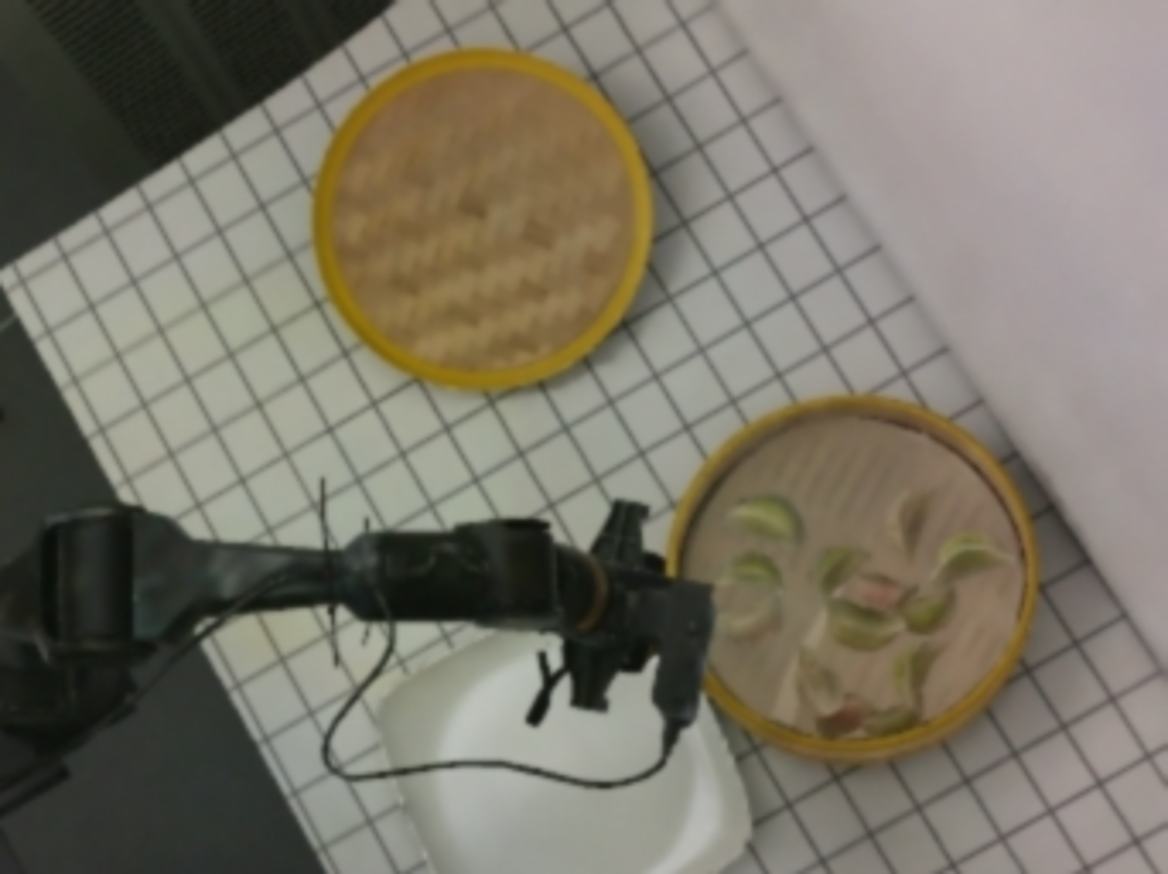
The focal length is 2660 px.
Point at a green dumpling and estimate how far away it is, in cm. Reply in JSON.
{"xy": [841, 616], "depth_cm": 190.3}
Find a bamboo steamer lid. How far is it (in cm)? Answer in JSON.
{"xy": [473, 165], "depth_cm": 204.8}
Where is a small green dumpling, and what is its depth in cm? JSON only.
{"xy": [930, 612], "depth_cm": 189.8}
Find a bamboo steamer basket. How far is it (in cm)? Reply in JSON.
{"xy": [906, 418], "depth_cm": 192.8}
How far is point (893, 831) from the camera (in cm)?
191.3
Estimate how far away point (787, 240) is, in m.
2.020
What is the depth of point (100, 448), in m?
2.098
